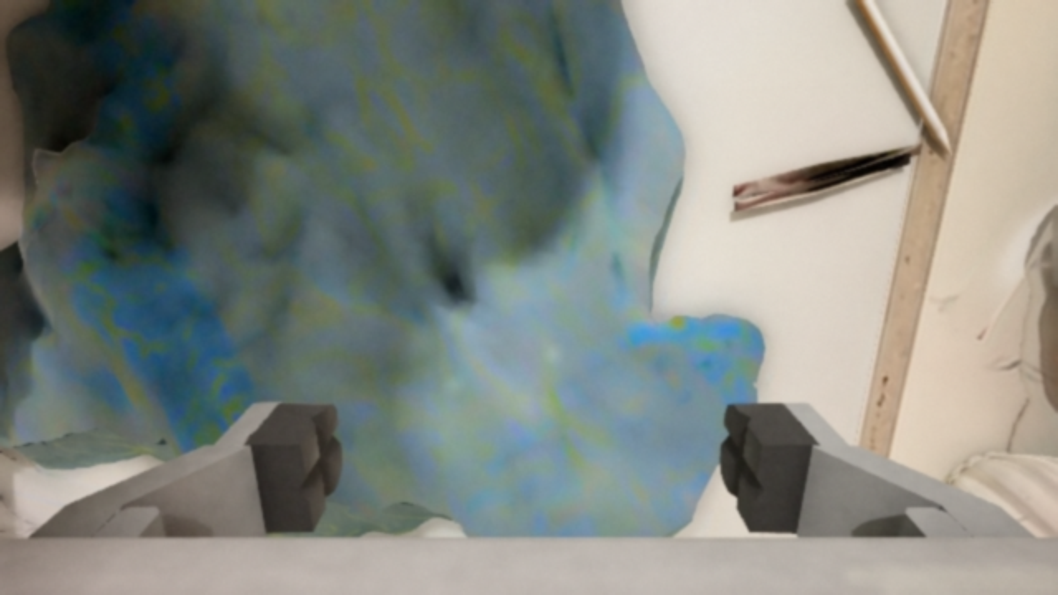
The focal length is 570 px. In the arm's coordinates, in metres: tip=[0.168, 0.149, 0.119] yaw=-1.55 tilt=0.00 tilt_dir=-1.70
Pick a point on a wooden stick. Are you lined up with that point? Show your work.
Wooden stick: at (915, 95)
Where the gripper would land: (529, 251)
Offset right in the picture ≈ 0.169 m
Offset up in the picture ≈ 0.067 m
Picture right, in the arm's axes = (cos(yaw), sin(yaw)) = (cos(-1.55), sin(-1.55)) = (0.021, -1.000)
Picture up, in the arm's axes = (-sin(yaw), cos(yaw)) = (1.000, 0.021)
Move = offset right · picture right + offset up · picture up = 0.169 · (0.021, -1.000) + 0.067 · (1.000, 0.021) = (0.071, -0.168) m
Goal = tip + move = (0.168, 0.149) + (0.071, -0.168) = (0.239, -0.019) m
Length of the move = √(0.071² + (-0.168)²) = 0.182 m
Lined up (within 0.02 m)? 0.182 ≥ 0.02, so no
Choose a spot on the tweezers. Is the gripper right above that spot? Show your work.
Tweezers: at (835, 172)
Where the gripper would land: (529, 251)
Offset right in the picture ≈ 0.142 m
Offset up in the picture ≈ 0.034 m
Picture right, in the arm's axes = (cos(yaw), sin(yaw)) = (cos(-1.55), sin(-1.55)) = (0.021, -1.000)
Picture up, in the arm's axes = (-sin(yaw), cos(yaw)) = (1.000, 0.021)
Move = offset right · picture right + offset up · picture up = 0.142 · (0.021, -1.000) + 0.034 · (1.000, 0.021) = (0.037, -0.141) m
Goal = tip + move = (0.168, 0.149) + (0.037, -0.141) = (0.205, 0.008) m
Length of the move = √(0.037² + (-0.141)²) = 0.146 m
Lined up (within 0.02 m)? 0.146 ≥ 0.02, so no
